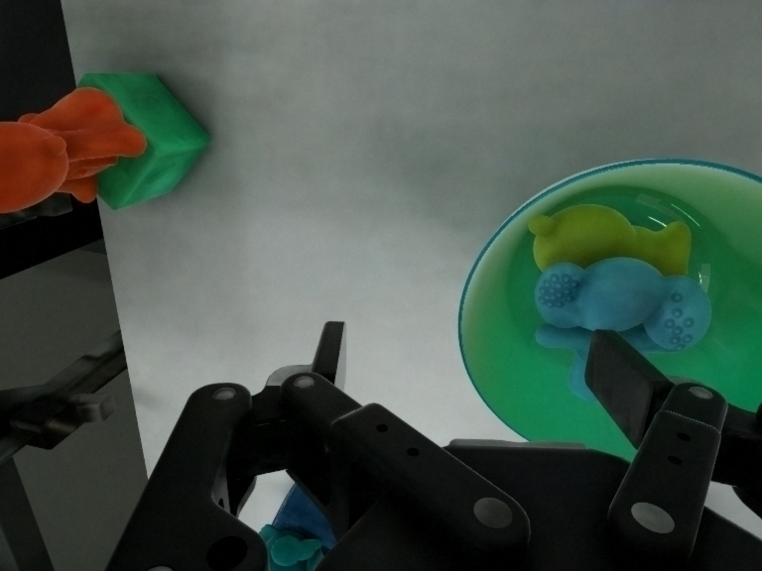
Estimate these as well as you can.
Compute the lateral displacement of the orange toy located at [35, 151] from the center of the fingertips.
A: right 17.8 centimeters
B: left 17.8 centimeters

B

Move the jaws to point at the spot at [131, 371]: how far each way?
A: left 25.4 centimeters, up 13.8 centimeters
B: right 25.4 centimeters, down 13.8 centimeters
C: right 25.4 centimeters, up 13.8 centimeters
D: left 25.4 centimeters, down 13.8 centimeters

D

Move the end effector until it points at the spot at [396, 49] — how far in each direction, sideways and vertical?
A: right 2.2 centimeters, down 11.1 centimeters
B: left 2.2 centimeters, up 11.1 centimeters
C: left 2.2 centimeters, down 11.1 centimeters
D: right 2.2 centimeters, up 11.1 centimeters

B

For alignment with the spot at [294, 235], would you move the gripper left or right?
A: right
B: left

B

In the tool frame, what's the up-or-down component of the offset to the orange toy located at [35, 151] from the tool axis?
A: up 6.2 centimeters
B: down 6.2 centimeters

A

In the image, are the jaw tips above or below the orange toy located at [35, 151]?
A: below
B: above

A

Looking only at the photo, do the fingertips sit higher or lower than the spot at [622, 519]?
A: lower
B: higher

B

